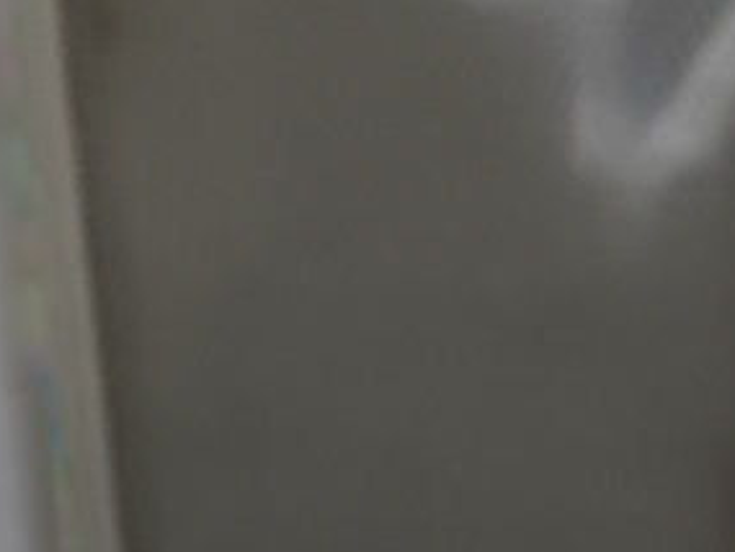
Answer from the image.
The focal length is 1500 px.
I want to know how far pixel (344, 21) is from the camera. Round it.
Roughly 9 cm.
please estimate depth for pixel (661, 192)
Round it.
Pixel (661, 192) sits about 9 cm away.
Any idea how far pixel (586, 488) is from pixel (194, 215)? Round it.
approx 3 cm
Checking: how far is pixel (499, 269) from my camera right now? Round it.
That's 9 cm.
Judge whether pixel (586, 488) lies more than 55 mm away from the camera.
Yes.
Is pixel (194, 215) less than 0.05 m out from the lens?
No.
